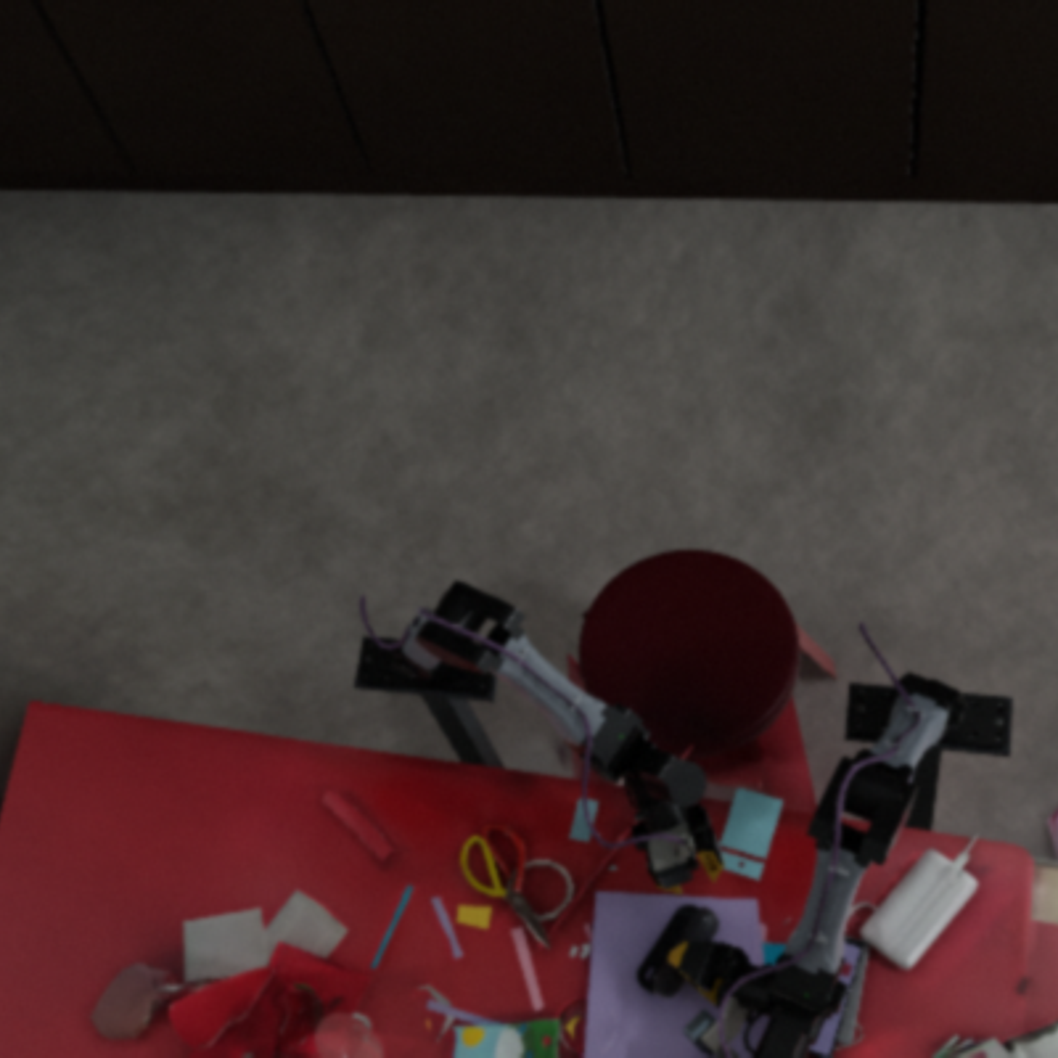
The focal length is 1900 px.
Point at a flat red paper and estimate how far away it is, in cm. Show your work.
Pixel: (305, 969)
Edges: (270, 960), (356, 1003)
Apparent size = sqrt((356 - 270)^2 + (1003 - 960)^2) = 96 px
True size ≈ 14.0 cm
Depth = focal length * true size / apparent size = 1900 * 14.0 / 96 = 277.1 cm
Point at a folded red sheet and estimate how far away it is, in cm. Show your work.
Pixel: (257, 1001)
Edges: (182, 1041), (314, 993)
Apparent size = sqrt((314 - 182)^2 + (1041 - 993)^2) = 140 px
True size ≈ 19.5 cm
Depth = focal length * true size / apparent size = 1900 * 19.5 / 140 = 264.6 cm
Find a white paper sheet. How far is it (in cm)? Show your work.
Pixel: (226, 935)
Edges: (185, 950), (264, 939)
Apparent size = sqrt((264 - 185)^2 + (950 - 939)^2) = 80 px
True size ≈ 11.8 cm
Depth = focal length * true size / apparent size = 1900 * 11.8 / 80 = 280.2 cm
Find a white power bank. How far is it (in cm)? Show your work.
Pixel: (905, 940)
Edges: (883, 951), (965, 853)
Apparent size = sqrt((965 - 883)^2 + (951 - 853)^2) = 128 px
True size ≈ 16.9 cm
Depth = focal length * true size / apparent size = 1900 * 16.9 / 128 = 250.9 cm
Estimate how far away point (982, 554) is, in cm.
340.1
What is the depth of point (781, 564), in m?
3.497
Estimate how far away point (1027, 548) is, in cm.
338.2
